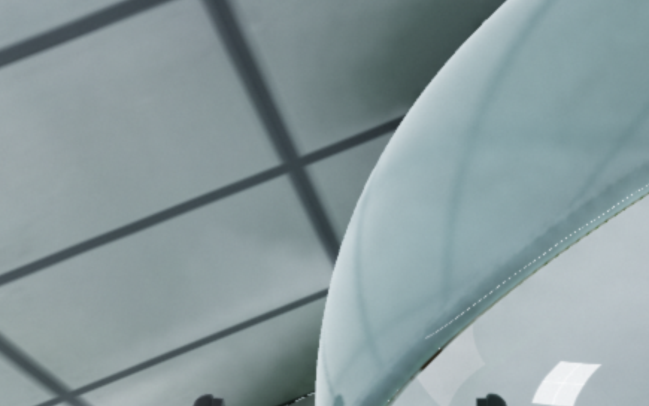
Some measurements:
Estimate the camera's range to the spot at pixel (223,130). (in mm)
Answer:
Approximately 140 millimetres.
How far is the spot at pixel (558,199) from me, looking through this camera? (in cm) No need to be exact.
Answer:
I'd say 9 centimetres.
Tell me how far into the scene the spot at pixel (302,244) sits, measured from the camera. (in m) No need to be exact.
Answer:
Around 0.17 metres.
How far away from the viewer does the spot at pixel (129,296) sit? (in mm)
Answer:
167 millimetres.
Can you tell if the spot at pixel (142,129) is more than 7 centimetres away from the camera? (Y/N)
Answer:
Y
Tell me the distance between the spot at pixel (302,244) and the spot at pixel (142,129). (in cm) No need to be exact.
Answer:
4 centimetres
